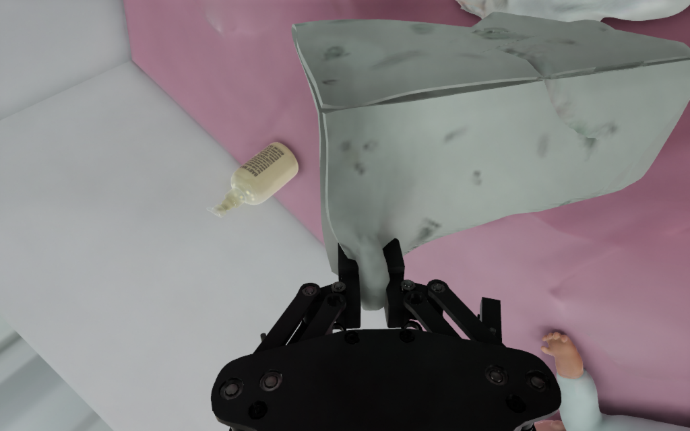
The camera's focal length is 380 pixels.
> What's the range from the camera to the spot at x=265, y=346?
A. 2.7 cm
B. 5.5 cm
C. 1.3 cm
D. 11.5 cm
D
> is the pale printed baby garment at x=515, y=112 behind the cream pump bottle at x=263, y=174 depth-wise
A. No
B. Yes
A
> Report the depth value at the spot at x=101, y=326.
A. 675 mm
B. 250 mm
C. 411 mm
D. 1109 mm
A
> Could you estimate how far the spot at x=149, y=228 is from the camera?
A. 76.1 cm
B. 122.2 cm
A
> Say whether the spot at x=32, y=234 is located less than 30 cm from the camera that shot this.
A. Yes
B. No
B
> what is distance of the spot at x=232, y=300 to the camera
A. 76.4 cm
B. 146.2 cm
A
